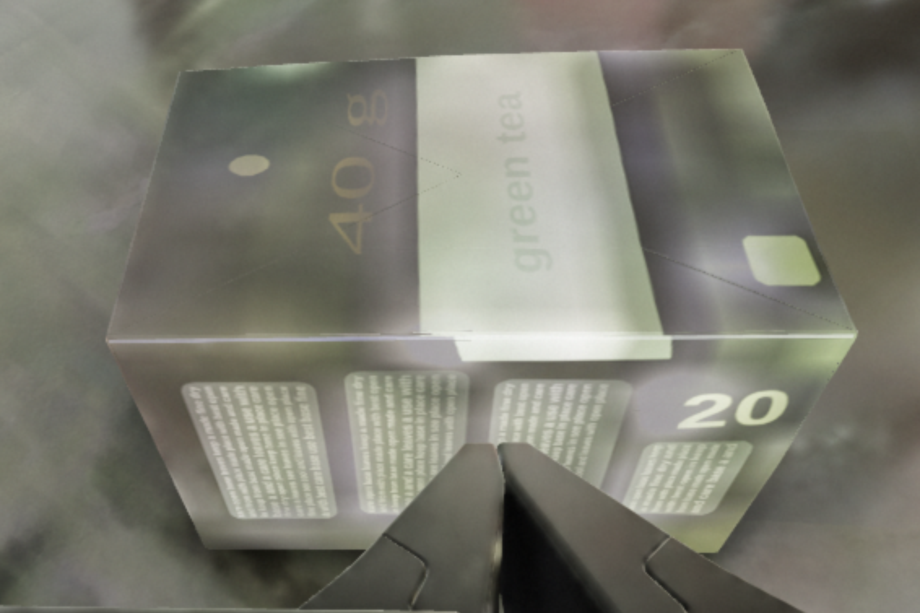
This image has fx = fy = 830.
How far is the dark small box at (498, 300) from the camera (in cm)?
14.7
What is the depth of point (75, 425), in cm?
24.4
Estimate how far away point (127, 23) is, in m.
0.38
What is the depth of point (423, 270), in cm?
15.1
